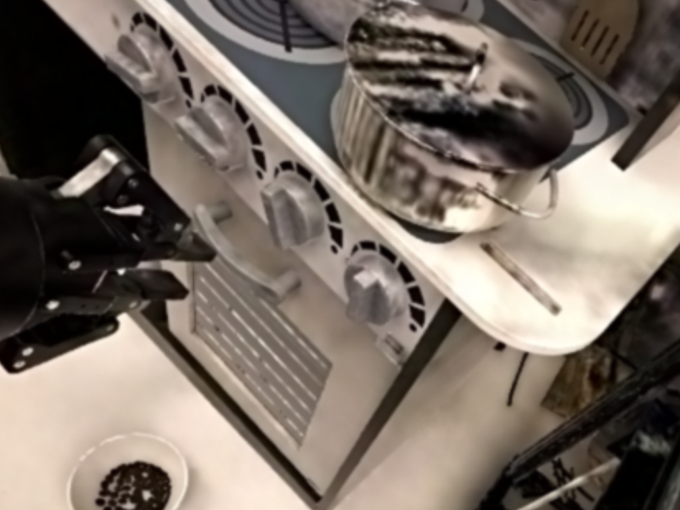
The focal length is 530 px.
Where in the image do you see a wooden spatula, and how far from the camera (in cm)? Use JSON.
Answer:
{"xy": [619, 9], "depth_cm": 39.5}

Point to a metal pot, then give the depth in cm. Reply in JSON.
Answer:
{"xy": [473, 104], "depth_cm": 25.4}

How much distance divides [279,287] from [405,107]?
7.20 inches

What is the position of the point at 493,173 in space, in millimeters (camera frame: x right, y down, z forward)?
(74, -35, 244)

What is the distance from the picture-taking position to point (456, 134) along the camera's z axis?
24.2cm

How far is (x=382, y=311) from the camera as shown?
0.31m

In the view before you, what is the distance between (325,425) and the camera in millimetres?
496

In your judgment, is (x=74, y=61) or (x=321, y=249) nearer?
(x=321, y=249)

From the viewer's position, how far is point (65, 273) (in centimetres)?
29.2

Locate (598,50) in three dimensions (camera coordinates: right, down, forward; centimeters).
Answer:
(20.9, -15.6, 41.7)

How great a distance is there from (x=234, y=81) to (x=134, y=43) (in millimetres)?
100

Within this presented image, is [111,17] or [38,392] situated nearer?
[111,17]

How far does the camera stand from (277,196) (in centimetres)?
33.4

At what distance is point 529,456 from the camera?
0.64 metres

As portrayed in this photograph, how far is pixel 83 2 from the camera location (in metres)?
0.45

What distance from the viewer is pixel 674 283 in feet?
3.56

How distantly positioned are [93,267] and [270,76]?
0.459 feet

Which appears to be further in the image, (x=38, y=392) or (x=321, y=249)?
(x=38, y=392)

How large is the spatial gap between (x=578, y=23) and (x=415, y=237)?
269 millimetres
